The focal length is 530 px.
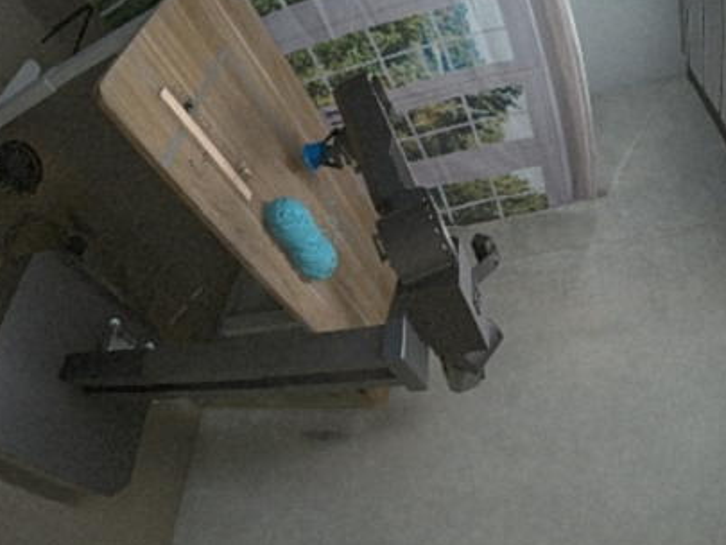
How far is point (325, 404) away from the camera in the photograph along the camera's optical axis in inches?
80.05

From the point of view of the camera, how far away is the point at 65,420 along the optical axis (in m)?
1.305

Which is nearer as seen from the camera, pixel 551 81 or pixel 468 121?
pixel 551 81

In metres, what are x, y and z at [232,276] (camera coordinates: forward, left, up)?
(2.617, 0.656, -0.024)

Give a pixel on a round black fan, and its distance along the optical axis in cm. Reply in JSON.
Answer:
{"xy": [13, 178], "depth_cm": 141.3}

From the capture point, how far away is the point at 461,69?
1.567m

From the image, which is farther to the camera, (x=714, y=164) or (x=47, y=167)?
(x=714, y=164)

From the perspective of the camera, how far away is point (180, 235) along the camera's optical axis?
90.11 inches

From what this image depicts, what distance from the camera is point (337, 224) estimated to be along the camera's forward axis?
1758 millimetres

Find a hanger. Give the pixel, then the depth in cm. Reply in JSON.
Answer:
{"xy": [226, 173], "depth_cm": 118.2}

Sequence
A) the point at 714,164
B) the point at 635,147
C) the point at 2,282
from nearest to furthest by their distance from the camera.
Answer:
the point at 2,282 < the point at 714,164 < the point at 635,147

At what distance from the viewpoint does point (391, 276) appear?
218.9 cm

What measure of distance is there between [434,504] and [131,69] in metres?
1.536

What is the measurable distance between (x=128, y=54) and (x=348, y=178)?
1.080 metres

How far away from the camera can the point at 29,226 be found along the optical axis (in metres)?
1.541

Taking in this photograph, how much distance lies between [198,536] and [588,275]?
1.827 metres

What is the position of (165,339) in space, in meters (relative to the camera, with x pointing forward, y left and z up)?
(2.103, 0.818, -0.285)

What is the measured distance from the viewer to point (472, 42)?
4.845ft

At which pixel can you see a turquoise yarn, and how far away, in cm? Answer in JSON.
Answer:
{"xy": [307, 242], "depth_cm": 134.9}

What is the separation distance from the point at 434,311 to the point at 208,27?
2.927ft
